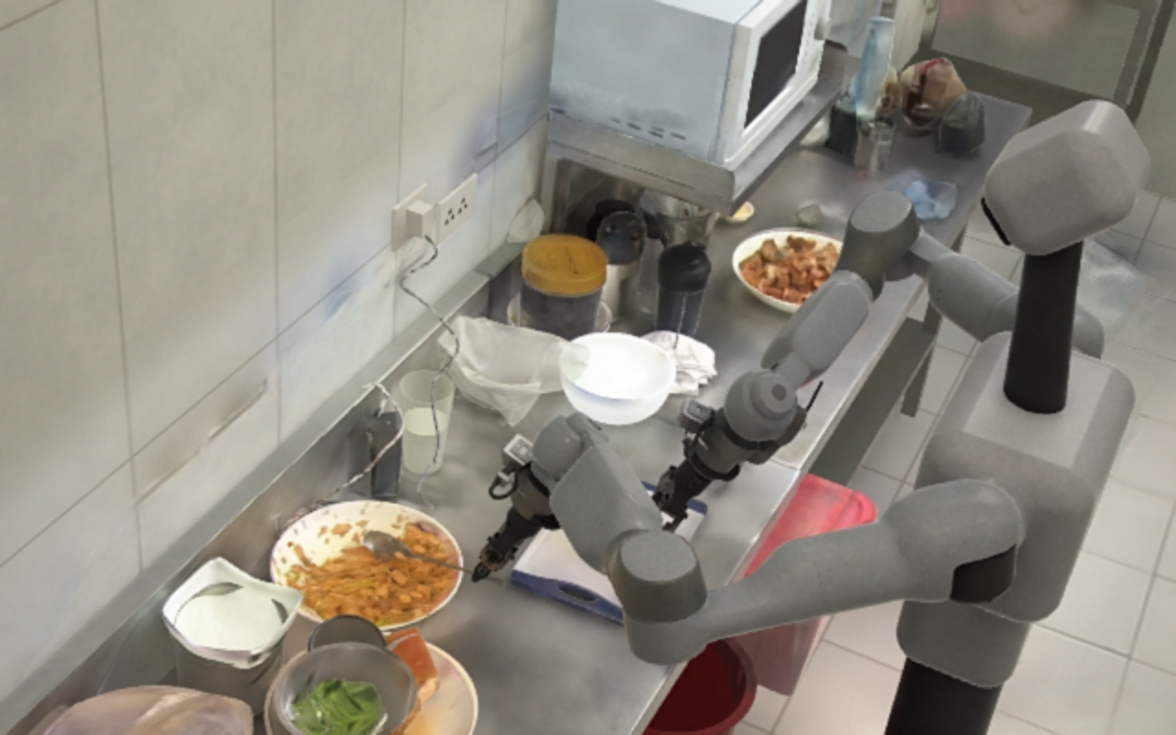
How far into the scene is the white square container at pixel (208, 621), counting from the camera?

2.16 meters

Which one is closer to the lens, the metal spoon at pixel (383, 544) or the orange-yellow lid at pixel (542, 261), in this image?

The metal spoon

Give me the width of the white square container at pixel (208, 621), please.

0.16 meters

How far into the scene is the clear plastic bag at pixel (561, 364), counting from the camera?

2.66 meters

